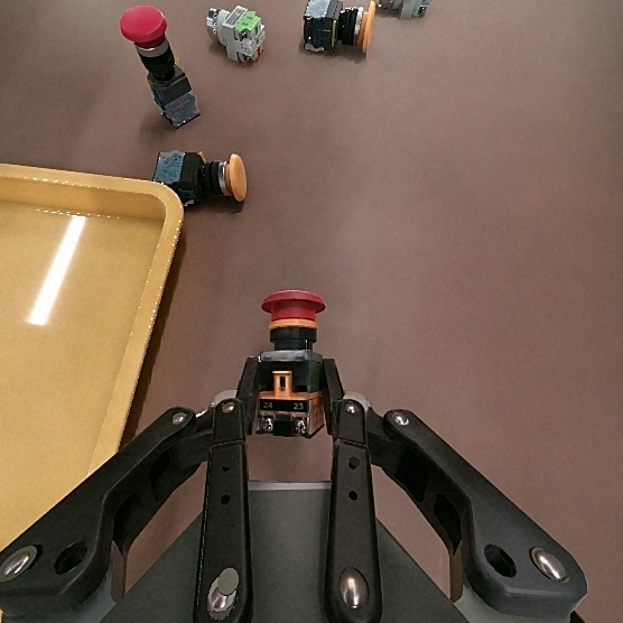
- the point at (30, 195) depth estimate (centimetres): 21
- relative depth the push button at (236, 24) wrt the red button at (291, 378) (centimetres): 15
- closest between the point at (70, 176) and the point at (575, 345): point at (70, 176)
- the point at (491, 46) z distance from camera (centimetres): 34
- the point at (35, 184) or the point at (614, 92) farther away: point at (614, 92)
